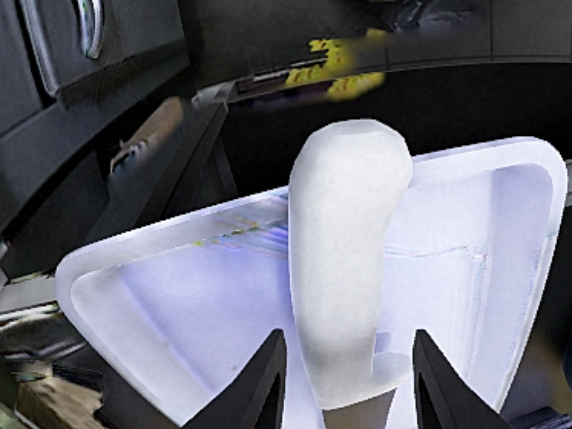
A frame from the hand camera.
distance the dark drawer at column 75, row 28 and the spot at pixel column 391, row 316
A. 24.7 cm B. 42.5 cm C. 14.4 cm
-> B. 42.5 cm
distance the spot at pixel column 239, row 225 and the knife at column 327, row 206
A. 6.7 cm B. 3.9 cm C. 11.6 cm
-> B. 3.9 cm
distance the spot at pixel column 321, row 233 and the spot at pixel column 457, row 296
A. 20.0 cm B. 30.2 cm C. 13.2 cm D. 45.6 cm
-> C. 13.2 cm
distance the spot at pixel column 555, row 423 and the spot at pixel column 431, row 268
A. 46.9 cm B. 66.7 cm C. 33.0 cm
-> C. 33.0 cm
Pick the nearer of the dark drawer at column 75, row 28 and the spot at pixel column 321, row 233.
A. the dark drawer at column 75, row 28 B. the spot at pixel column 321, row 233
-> B. the spot at pixel column 321, row 233
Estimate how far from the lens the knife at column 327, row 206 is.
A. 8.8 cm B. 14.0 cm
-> A. 8.8 cm
